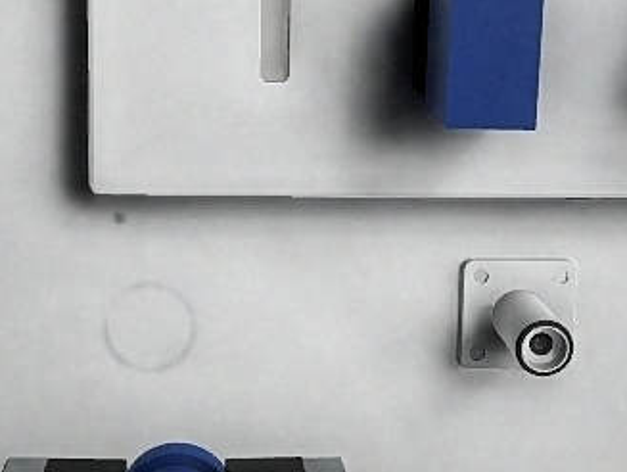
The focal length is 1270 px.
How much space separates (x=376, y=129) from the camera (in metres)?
0.19

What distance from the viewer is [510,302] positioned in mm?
197

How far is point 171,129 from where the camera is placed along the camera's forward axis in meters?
0.18

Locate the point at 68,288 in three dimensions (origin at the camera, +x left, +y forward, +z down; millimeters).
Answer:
(38, 197, 8)

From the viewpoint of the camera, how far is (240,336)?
0.20 metres

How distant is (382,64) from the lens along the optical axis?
0.18 m

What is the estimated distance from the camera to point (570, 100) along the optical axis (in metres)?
0.19

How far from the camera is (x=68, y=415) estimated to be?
0.20m

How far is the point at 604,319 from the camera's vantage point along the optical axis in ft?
0.67

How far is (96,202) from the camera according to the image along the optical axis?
0.635 feet

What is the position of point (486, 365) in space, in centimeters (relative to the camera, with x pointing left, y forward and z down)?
(-2.7, 20.4, 2.0)

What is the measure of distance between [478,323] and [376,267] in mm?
18

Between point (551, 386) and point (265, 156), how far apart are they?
6.1 centimetres

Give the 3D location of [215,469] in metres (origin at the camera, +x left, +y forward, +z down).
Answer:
(0.012, 0.163, 0.029)
